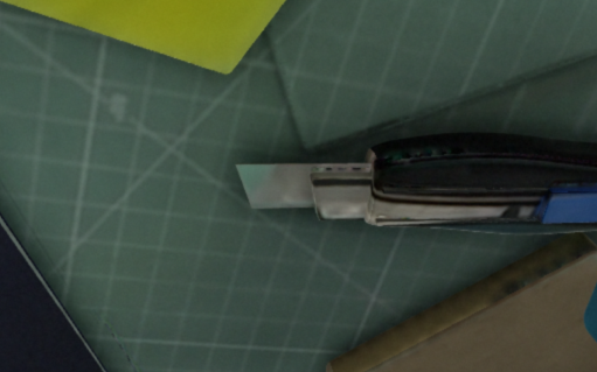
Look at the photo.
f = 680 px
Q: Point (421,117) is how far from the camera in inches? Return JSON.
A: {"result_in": 8.0}
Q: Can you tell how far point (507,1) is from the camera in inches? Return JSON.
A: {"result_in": 7.5}
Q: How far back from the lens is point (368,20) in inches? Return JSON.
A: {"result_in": 7.3}
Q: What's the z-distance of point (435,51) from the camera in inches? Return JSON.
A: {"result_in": 7.6}
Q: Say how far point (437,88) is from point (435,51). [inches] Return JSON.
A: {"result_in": 0.5}
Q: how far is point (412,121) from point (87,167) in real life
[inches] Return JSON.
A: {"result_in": 3.8}
